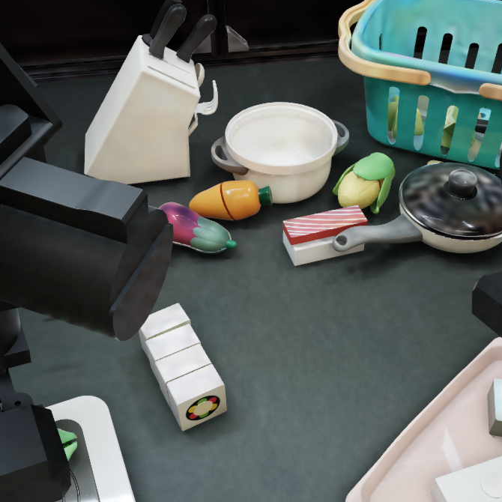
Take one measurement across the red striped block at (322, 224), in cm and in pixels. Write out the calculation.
Real span ≈ 8.0 cm
Opposite edges: (284, 233), (364, 216)
Apparent span = √((364 - 284)² + (233 - 216)²) = 82 px
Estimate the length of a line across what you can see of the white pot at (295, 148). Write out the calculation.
Real span ≈ 12.1 cm
Opposite edges: (232, 118), (328, 176)
Apparent span = √((328 - 232)² + (176 - 118)²) = 112 px
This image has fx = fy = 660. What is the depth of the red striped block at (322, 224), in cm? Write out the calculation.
Distance from the camera = focal length · real span / apparent span = 660 · 8.0 / 82 = 64.4 cm
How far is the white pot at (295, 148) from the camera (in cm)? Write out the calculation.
Distance from the camera = focal length · real span / apparent span = 660 · 12.1 / 112 = 71.3 cm
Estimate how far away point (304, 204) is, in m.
0.693
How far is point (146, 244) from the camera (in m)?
0.269
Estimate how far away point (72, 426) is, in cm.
46.4
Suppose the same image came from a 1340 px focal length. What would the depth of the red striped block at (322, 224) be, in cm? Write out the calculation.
Distance from the camera = focal length · real span / apparent span = 1340 · 8.0 / 82 = 130.7 cm
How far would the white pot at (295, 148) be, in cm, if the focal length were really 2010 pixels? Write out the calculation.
Distance from the camera = focal length · real span / apparent span = 2010 · 12.1 / 112 = 217.2 cm
